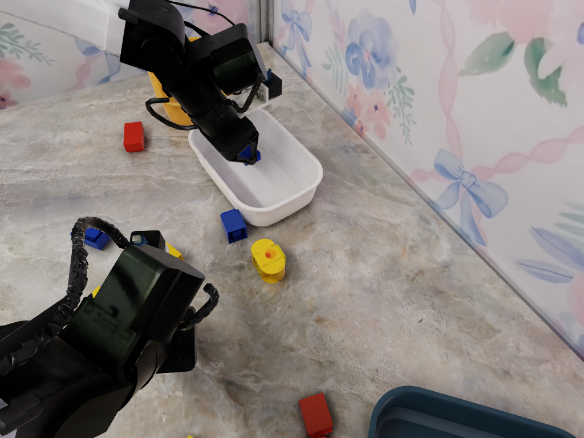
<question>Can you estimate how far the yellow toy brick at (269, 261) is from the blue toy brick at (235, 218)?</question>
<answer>Close to 0.098 m.</answer>
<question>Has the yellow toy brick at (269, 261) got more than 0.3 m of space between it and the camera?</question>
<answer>yes</answer>
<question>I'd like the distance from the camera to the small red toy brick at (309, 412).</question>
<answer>Around 0.439 m.</answer>
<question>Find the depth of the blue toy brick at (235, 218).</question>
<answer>The camera is 0.587 m from the blue toy brick at (235, 218).</answer>
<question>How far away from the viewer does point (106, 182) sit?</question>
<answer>Looks like 0.665 m.</answer>
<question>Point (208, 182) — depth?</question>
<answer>Around 0.674 m.</answer>
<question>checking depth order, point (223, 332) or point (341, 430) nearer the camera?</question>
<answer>Closer: point (341, 430)</answer>
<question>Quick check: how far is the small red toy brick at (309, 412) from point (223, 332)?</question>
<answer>About 0.155 m.</answer>
